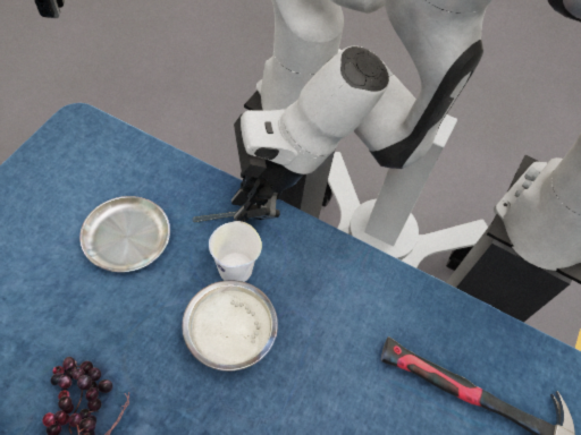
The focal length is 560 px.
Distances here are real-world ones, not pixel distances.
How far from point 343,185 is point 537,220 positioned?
0.78 m

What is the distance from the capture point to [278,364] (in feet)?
2.71

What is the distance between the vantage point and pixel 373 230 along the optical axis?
1.34m

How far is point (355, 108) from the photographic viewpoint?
0.70 m

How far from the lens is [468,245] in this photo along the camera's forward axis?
5.133 feet

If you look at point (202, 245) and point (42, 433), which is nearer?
point (42, 433)

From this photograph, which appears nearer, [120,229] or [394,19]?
[394,19]

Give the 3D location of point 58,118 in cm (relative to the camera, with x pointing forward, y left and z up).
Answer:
(102.4, 42.2, 18.1)

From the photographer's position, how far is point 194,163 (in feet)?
3.27

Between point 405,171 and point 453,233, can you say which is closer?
point 405,171

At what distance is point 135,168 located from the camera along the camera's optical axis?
98.2 centimetres

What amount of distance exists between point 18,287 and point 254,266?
0.36 metres

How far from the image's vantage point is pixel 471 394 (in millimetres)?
800

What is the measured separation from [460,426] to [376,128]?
438mm

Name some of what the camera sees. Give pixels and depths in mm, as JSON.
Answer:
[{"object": "white cup", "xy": [234, 253], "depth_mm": 906}, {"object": "metal bowl", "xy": [203, 297], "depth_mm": 833}, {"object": "silver metal plate", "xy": [145, 230], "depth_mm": 919}, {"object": "dark red grapes", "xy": [82, 420], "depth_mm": 740}]

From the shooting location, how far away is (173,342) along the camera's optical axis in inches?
32.62

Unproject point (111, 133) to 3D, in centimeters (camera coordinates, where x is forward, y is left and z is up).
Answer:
(101.7, 32.3, 15.3)

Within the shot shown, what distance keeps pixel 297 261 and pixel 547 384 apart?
419 mm
